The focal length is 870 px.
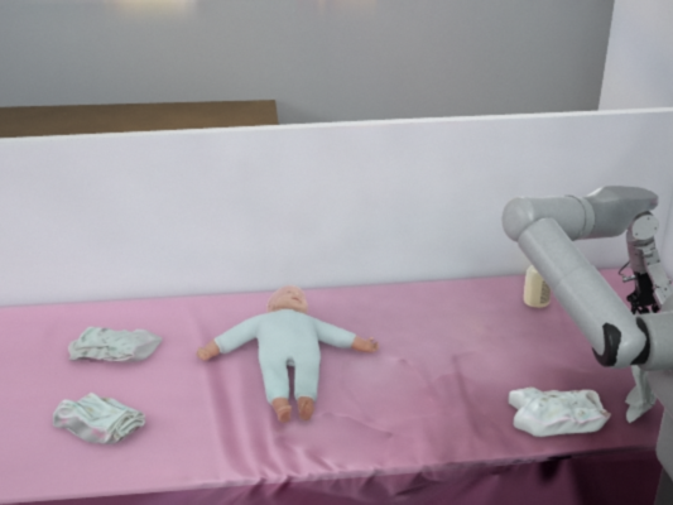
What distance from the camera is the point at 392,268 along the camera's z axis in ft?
8.521

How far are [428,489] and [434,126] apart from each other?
99.9 cm

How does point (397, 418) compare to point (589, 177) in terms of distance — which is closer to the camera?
point (397, 418)

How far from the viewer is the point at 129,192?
2385 millimetres

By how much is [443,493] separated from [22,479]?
915mm

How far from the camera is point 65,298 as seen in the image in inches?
98.37

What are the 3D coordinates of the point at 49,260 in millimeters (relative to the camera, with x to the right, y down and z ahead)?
(-804, 23, 2441)

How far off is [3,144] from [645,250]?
161.2 cm

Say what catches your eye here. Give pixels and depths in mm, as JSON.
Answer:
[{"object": "baby doll", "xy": [293, 326], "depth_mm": 2252}, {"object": "folded printed white cloth", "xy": [539, 413], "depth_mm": 2004}, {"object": "crumpled patterned cloth", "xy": [105, 347], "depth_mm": 2245}]

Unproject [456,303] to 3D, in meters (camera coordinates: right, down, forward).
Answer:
(0.346, 0.147, 2.515)

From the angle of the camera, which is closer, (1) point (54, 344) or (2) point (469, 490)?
(2) point (469, 490)

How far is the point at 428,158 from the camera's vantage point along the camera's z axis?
245.5 cm

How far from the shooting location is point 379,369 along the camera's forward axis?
7.294ft

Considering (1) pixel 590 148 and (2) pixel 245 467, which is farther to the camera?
(1) pixel 590 148

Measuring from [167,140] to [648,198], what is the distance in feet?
4.047

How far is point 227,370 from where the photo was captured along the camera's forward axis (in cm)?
221.4

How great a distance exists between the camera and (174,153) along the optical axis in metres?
2.352

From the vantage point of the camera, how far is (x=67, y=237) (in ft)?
7.935
